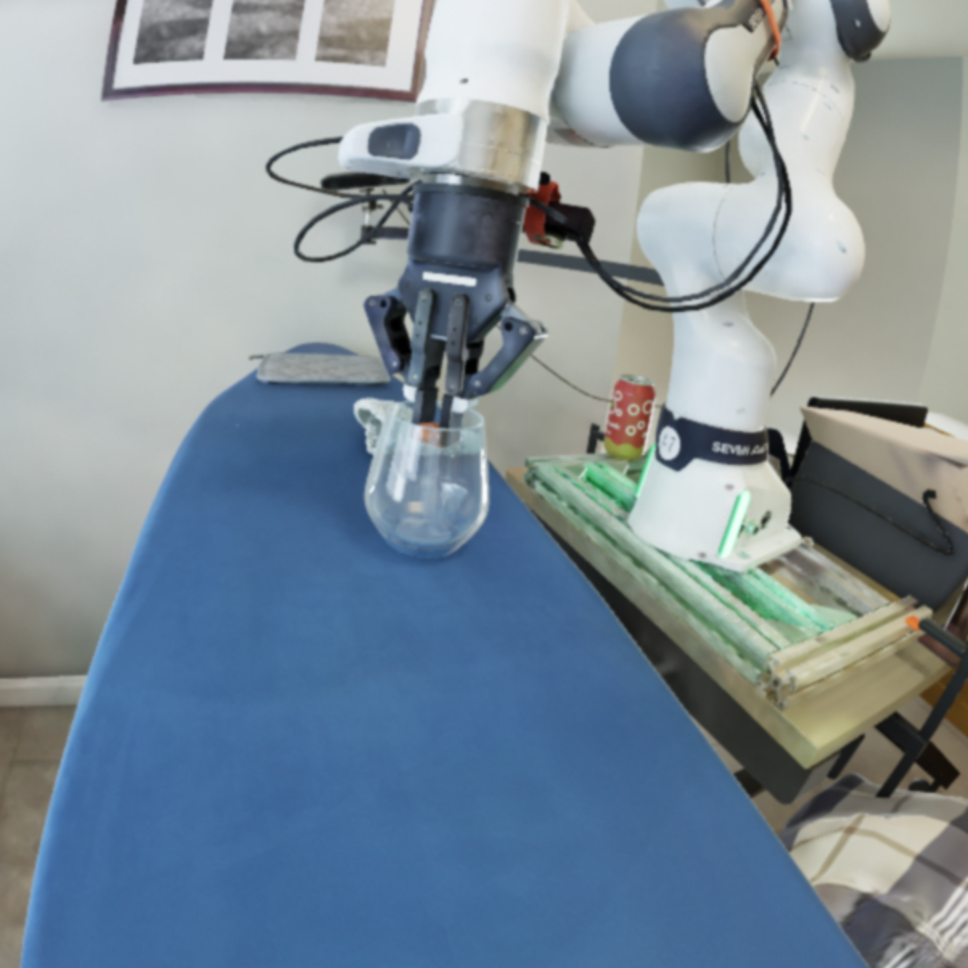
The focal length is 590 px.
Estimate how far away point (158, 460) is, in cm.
112.6
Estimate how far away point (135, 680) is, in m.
0.269
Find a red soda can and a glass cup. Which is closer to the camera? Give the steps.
Red soda can: pixel (624, 423), depth ~ 82.4 cm
Glass cup: pixel (433, 465), depth ~ 38.8 cm
Comparison: 38.8 < 82.4
Closer to the camera: glass cup
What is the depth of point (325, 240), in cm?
106.1
